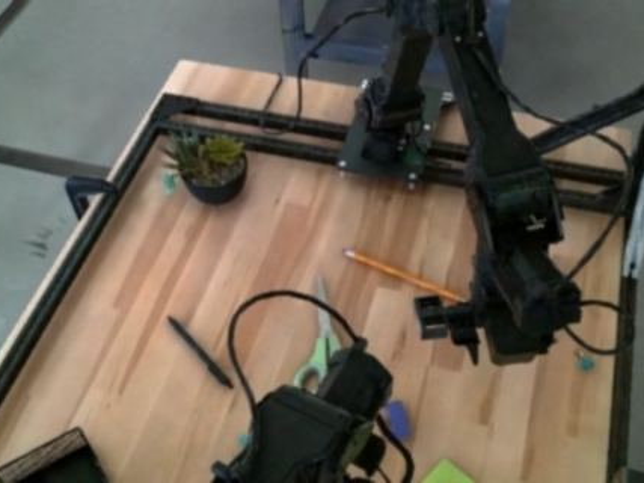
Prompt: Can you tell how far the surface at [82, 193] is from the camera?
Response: 46.3 in

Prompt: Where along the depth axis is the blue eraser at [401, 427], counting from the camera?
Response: 37.0 in

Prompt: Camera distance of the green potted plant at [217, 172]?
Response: 45.1 in

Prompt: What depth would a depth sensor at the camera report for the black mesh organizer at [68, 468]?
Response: 36.6 in

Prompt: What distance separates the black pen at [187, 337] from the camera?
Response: 40.4 in

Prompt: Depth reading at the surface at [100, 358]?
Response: 40.3 in

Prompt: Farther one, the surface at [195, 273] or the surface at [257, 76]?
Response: the surface at [257, 76]

